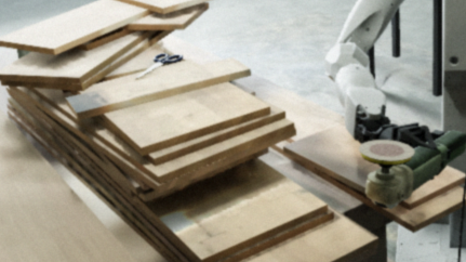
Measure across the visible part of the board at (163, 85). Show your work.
Physical span ≈ 41.3 cm
Edges: (70, 109), (245, 65)
Span in pixels = √((245 − 70)² + (109 − 65)²) = 180 px
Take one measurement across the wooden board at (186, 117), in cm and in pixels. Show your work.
Physical span ≈ 30.5 cm
Edges: (120, 135), (259, 99)
Span in pixels = √((259 − 120)² + (135 − 99)²) = 144 px
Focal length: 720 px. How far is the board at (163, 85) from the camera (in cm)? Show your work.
Distance = focal length × physical span / span in pixels = 720 × 41.3 / 180 = 165.2 cm
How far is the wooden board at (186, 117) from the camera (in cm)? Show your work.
Distance = focal length × physical span / span in pixels = 720 × 30.5 / 144 = 152.5 cm
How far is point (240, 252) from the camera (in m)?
1.39
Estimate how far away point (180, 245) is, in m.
1.46
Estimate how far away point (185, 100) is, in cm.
162.6
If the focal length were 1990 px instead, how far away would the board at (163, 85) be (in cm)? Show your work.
Distance = focal length × physical span / span in pixels = 1990 × 41.3 / 180 = 456.6 cm
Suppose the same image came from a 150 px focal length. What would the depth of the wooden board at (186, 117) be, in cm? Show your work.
Distance = focal length × physical span / span in pixels = 150 × 30.5 / 144 = 31.8 cm
